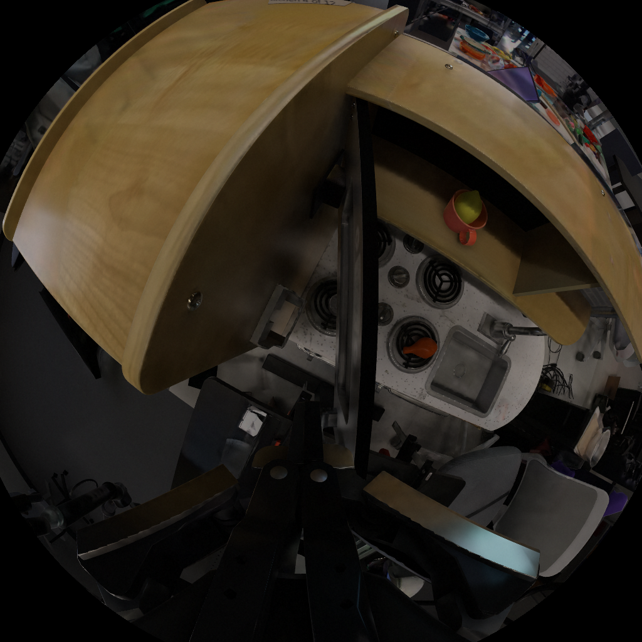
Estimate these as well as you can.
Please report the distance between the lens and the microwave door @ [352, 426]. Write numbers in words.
Fifteen centimetres.
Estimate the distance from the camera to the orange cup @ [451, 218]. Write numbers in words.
Twenty-seven centimetres.
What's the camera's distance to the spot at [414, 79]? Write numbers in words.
Twelve centimetres.
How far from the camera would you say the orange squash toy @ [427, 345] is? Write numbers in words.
Forty-nine centimetres.
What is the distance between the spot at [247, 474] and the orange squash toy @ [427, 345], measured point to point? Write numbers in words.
Fifty centimetres.
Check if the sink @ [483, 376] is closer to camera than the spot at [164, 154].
No.
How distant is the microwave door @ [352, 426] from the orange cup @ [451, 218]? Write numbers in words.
Twenty-eight centimetres.
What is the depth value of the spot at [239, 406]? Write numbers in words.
Thirty-nine centimetres.
